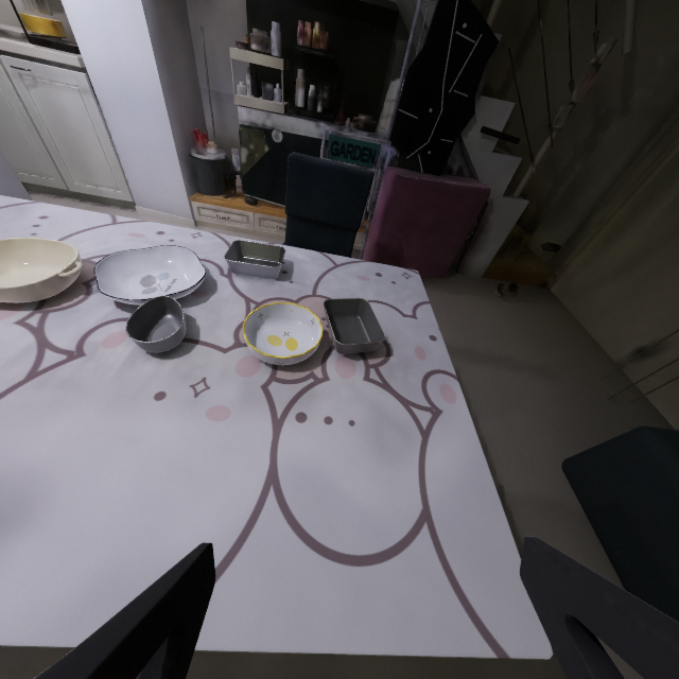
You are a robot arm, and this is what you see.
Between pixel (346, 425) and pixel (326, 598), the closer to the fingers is pixel (326, 598).
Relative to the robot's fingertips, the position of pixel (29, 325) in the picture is higher.
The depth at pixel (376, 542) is 31.5 cm.
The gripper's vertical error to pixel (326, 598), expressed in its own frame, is 24.3 cm down.
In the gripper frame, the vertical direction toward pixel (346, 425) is down.
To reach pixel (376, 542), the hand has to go right.
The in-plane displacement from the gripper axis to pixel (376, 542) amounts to 3.7 cm right and 22.2 cm down.
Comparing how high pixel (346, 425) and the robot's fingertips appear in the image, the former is higher.
